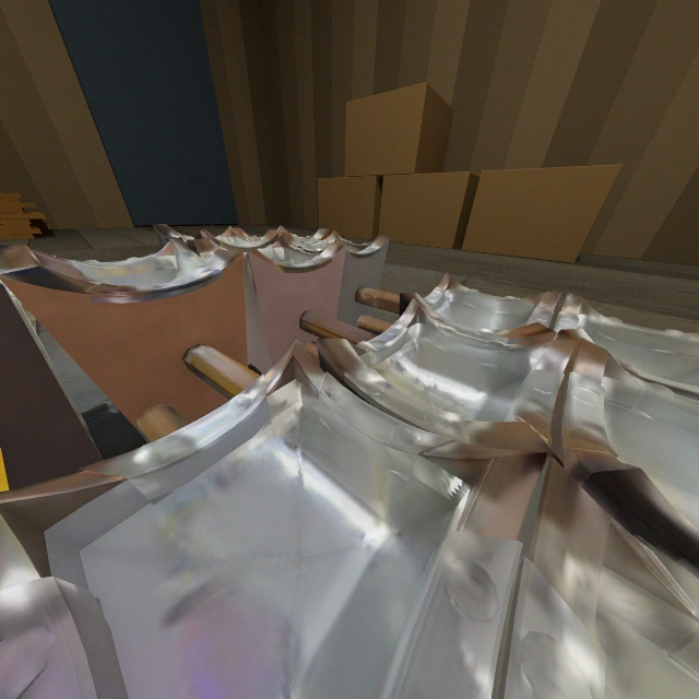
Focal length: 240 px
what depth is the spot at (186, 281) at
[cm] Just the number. 13.4
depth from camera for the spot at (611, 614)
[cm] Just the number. 5.0
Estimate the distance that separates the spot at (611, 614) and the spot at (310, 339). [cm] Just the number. 20.9
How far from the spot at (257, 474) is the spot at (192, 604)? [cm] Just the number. 3.2
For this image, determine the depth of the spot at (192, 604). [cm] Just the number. 5.6
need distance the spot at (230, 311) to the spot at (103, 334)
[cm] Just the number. 6.3
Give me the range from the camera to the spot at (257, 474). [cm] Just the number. 8.3
